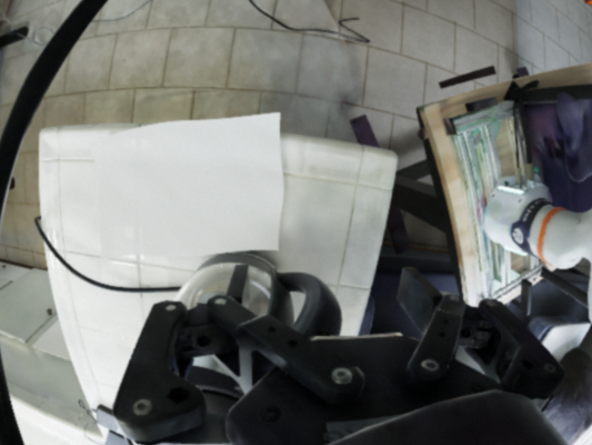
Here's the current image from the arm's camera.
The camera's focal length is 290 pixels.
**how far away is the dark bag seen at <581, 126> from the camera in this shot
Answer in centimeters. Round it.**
38cm from the camera.

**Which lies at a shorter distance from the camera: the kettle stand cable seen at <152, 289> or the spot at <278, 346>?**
The spot at <278, 346> is nearer.

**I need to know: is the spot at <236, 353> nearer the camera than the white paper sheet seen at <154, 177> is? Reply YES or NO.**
YES

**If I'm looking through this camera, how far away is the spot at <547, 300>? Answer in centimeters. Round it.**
I'd say 110cm.

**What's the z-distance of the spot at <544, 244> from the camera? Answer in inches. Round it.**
Roughly 16in.

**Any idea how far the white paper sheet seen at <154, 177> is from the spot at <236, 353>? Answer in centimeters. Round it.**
Best guess: 33cm.

